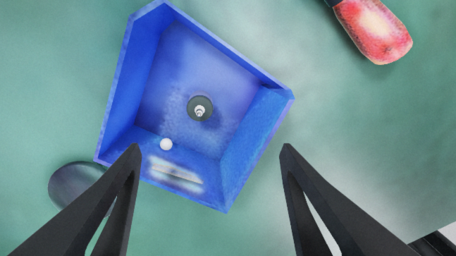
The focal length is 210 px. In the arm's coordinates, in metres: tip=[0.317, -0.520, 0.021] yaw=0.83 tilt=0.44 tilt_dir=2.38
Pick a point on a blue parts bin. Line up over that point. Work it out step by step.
Blue parts bin: at (144, 94)
Where the gripper would land: (208, 111)
Offset right in the image: about -0.056 m
Offset up in the image: about 0.015 m
Image right, in the arm's axes = (cos(yaw), sin(yaw)) = (cos(0.83), sin(0.83)) = (0.675, 0.738)
Image up, in the arm's axes = (-sin(yaw), cos(yaw)) = (-0.738, 0.675)
Move = offset right * image right + offset up * image up = -0.056 * (0.675, 0.738) + 0.015 * (-0.738, 0.675) = (-0.049, -0.031) m
Target = tip + move = (0.317, -0.520) + (-0.049, -0.031) = (0.268, -0.551) m
Distance to move = sqrt((-0.049)^2 + (-0.031)^2) = 0.058 m
Lined up before moving (within 0.02 m)? 0.058 >= 0.02, so no
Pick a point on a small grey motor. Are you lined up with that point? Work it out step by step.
Small grey motor: at (204, 102)
Where the gripper would land: (208, 111)
Offset right in the image: about -0.004 m
Offset up in the image: about 0.015 m
Image right, in the arm's axes = (cos(yaw), sin(yaw)) = (cos(0.83), sin(0.83)) = (0.675, 0.738)
Image up, in the arm's axes = (-sin(yaw), cos(yaw)) = (-0.738, 0.675)
Move = offset right * image right + offset up * image up = -0.004 * (0.675, 0.738) + 0.015 * (-0.738, 0.675) = (-0.014, 0.007) m
Target = tip + move = (0.317, -0.520) + (-0.014, 0.007) = (0.303, -0.513) m
Distance to move = sqrt((-0.014)^2 + 0.007^2) = 0.016 m
Lined up (within 0.02 m)? 0.016 < 0.02, so yes
